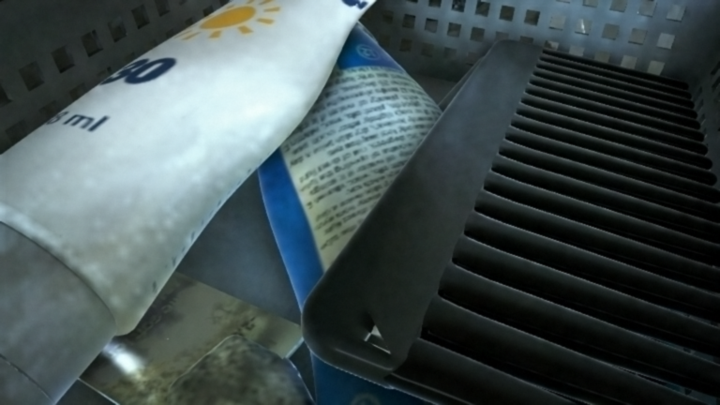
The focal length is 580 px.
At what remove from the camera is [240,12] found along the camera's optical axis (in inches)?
5.40

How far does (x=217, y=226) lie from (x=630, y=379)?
4.09 inches

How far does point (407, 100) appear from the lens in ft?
0.466

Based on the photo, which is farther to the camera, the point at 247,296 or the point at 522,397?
the point at 247,296

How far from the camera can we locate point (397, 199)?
0.098m

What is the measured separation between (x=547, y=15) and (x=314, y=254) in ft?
0.411

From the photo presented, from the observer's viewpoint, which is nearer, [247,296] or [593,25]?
[247,296]

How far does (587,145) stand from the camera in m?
0.128

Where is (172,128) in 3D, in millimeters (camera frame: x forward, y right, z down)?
(104, -34, -13)

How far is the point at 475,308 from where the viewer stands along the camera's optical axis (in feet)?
0.259

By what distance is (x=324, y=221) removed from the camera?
0.119 m

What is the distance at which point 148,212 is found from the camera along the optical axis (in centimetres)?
9.8

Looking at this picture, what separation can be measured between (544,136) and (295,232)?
0.197 ft

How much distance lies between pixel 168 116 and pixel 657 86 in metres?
0.141

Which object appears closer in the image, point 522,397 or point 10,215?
point 522,397

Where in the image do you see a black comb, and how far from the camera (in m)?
(522,179), 0.111 m

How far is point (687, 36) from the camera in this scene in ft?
0.579

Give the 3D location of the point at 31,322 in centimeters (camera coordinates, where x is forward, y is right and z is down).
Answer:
(8.5, -4.9, 1.8)
